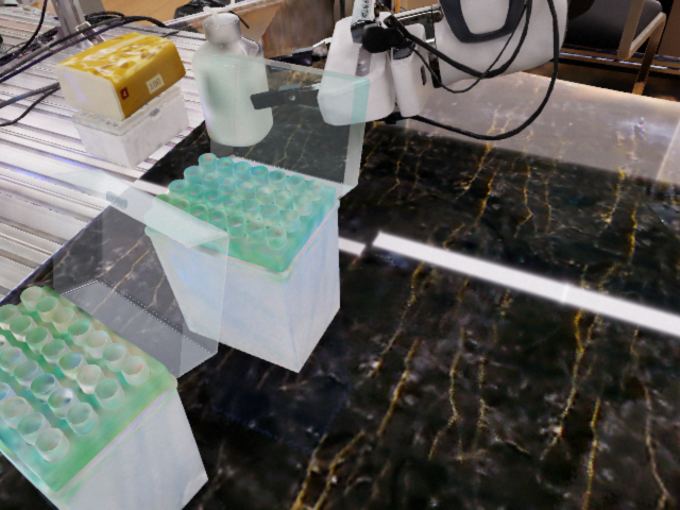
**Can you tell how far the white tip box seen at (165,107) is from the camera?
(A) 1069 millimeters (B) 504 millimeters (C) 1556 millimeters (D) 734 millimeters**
D

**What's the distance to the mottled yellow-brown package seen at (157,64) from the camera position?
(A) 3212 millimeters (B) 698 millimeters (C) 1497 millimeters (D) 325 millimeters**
B

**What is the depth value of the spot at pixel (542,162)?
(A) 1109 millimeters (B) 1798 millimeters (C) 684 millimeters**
C

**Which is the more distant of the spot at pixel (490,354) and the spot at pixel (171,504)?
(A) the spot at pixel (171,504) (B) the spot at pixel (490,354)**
B

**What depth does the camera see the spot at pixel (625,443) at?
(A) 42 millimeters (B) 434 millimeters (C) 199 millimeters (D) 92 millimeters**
B

